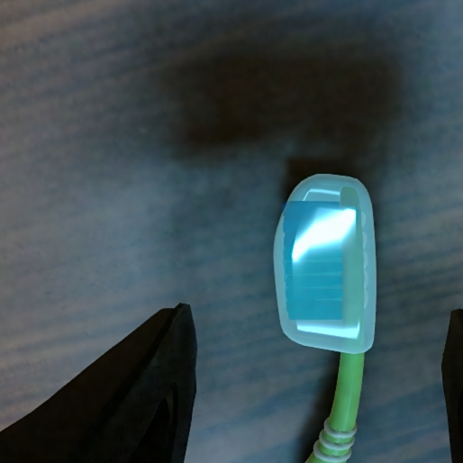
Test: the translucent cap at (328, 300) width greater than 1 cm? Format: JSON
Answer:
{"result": true}
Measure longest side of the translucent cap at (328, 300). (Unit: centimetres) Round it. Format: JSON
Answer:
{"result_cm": 4}
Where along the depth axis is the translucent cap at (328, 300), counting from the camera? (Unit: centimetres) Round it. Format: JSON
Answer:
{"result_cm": 12}
